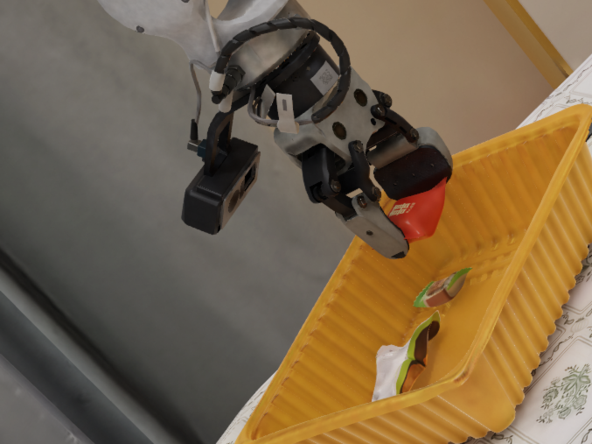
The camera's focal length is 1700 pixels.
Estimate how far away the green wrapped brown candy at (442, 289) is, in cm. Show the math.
Real size ≈ 4.0 cm
Edges: (413, 302), (464, 281)
Size in pixels = √((464 − 413)² + (302 − 281)²) = 55 px
Depth = focal length × real size ÷ size in pixels = 1700 × 4.0 ÷ 55 = 123.6 cm
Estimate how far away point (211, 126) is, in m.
1.137
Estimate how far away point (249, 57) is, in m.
1.086
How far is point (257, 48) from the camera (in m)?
1.084
